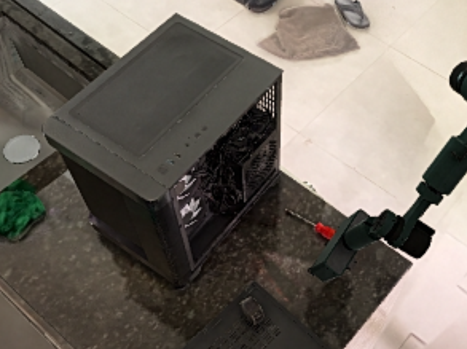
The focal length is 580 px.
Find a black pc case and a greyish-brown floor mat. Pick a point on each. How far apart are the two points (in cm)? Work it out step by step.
Black pc case: pixel (201, 209), depth ~ 132.3 cm
Greyish-brown floor mat: pixel (292, 40), depth ~ 301.7 cm
Gap across the image ~ 89.3 cm
Depth gap = 301.7 - 132.3 = 169.4 cm
Straight-line distance = sqrt(gap across the image**2 + depth gap**2) = sqrt(89.3**2 + 169.4**2) = 191.5 cm
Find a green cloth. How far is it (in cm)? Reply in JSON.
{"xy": [16, 217], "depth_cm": 134.7}
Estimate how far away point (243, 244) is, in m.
1.378
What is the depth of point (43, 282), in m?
1.301
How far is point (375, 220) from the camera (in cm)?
108.8
